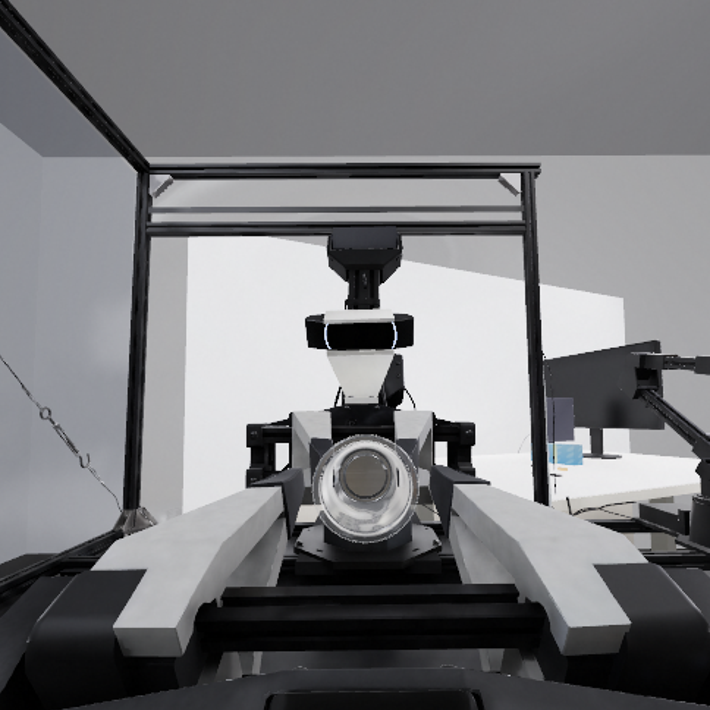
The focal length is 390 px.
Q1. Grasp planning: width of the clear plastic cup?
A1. 44 millimetres

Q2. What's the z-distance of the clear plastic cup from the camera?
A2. 179 millimetres

